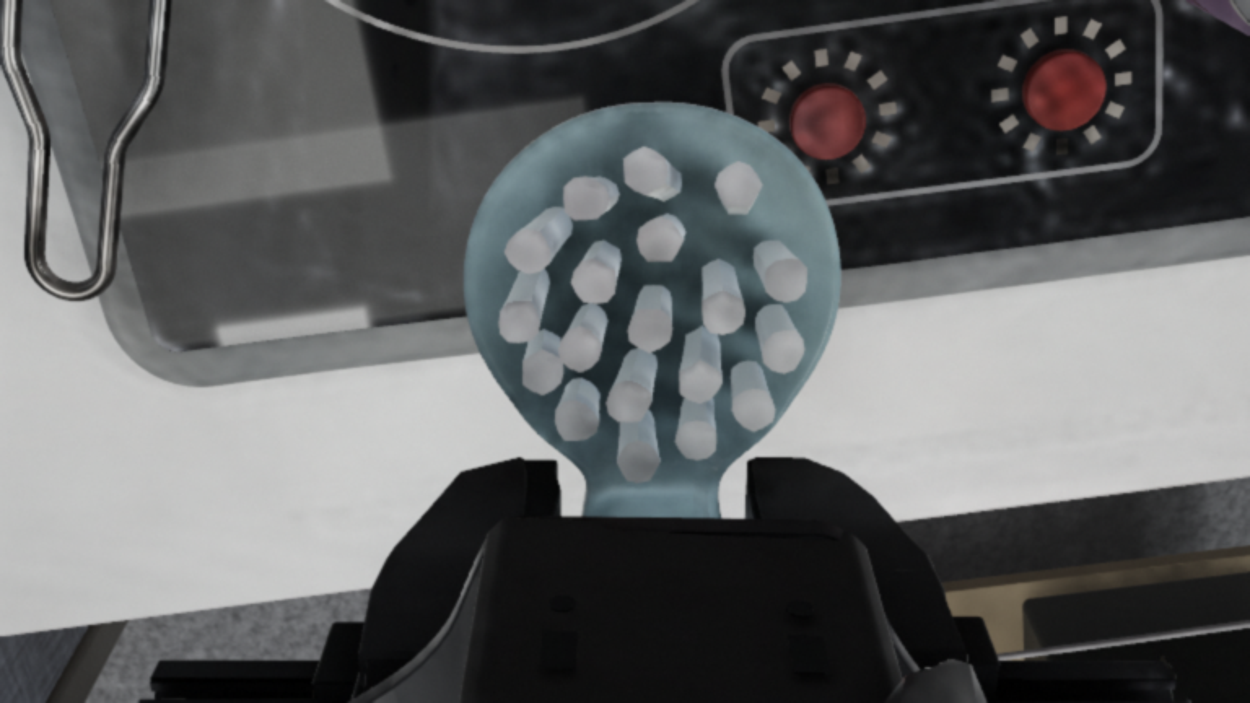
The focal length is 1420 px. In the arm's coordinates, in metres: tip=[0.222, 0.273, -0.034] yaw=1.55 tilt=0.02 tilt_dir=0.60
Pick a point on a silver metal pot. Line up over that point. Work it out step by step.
Silver metal pot: at (30, 103)
Going straight down, the gripper lands at: (641, 317)
Gap right in the picture ≈ -0.084 m
Gap up in the picture ≈ 0.043 m
Picture right, in the arm's axes = (cos(yaw), sin(yaw)) = (cos(1.55), sin(1.55)) = (0.021, 1.000)
Picture up, in the arm's axes = (-sin(yaw), cos(yaw)) = (-1.000, 0.021)
Move = gap right × picture right + gap up × picture up = -0.084 × (0.021, 1.000) + 0.043 × (-1.000, 0.021) = (-0.045, -0.083) m
Target = tip + move = (0.222, 0.273) + (-0.045, -0.083) = (0.177, 0.190) m
Distance to move = √((-0.045)² + (-0.083)²) = 0.094 m
Lined up to begin with (within 0.02 m)? 0.094 ≥ 0.02, so no
